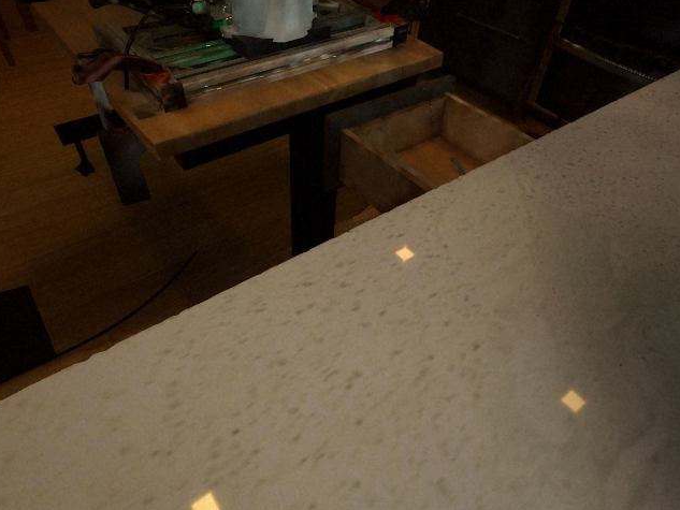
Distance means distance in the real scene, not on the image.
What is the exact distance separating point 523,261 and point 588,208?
0.080 m

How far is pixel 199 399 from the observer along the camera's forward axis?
0.685ft

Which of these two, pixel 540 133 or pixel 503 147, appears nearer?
pixel 503 147

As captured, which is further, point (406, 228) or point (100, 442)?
point (406, 228)

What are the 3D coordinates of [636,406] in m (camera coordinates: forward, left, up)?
(0.215, -0.138, -0.071)

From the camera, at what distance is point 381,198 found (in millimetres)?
788

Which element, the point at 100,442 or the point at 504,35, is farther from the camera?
the point at 504,35

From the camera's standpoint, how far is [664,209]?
321mm

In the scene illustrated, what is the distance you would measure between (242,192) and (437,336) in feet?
5.306

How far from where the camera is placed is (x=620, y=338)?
242 mm

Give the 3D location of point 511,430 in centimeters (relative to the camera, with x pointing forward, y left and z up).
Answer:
(20.5, -7.6, -7.7)

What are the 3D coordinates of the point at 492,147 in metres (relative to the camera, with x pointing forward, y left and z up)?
(0.874, -0.288, 0.203)

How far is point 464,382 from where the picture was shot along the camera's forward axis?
0.723ft

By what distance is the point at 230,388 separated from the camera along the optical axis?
213 millimetres

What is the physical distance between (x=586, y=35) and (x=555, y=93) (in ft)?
0.772

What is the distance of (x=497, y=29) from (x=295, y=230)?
1515mm

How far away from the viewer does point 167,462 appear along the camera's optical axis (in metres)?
0.189

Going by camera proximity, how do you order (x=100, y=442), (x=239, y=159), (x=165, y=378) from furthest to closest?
1. (x=239, y=159)
2. (x=165, y=378)
3. (x=100, y=442)

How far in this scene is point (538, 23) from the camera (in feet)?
6.107

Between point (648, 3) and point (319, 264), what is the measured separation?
179.0cm

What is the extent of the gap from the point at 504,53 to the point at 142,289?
1.763 meters

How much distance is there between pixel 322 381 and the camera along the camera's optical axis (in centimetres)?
21.8

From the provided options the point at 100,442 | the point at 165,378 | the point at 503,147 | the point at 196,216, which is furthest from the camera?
the point at 196,216
